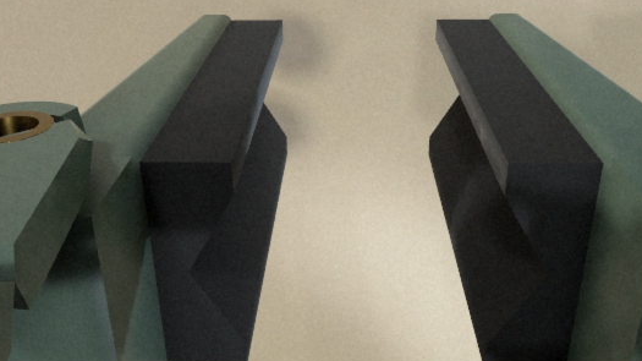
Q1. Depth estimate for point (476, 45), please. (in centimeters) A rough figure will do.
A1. 9

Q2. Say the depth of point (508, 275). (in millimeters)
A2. 66

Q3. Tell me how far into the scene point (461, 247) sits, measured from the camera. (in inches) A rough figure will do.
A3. 3

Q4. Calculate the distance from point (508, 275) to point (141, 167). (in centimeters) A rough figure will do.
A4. 4

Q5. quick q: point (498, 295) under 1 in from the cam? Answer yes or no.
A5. No

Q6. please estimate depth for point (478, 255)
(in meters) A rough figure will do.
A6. 0.07

